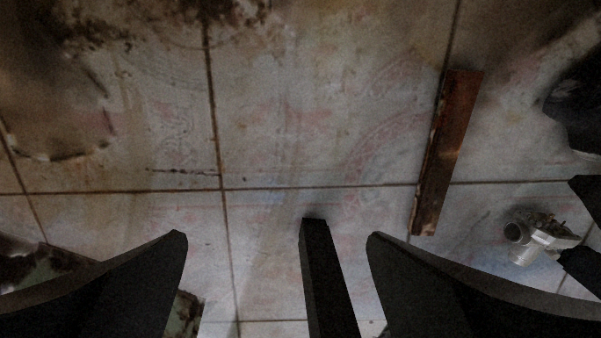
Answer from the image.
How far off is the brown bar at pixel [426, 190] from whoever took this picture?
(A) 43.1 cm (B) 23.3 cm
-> A
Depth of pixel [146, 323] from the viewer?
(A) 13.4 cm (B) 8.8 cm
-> B
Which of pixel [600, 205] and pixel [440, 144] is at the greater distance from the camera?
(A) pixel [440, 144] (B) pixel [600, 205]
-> A
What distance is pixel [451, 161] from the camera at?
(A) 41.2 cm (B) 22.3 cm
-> A
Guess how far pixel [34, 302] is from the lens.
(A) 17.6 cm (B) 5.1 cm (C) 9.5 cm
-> B
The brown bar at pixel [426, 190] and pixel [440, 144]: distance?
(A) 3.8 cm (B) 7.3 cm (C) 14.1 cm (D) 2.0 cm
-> B
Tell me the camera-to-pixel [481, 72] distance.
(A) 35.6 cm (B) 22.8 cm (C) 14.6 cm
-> A
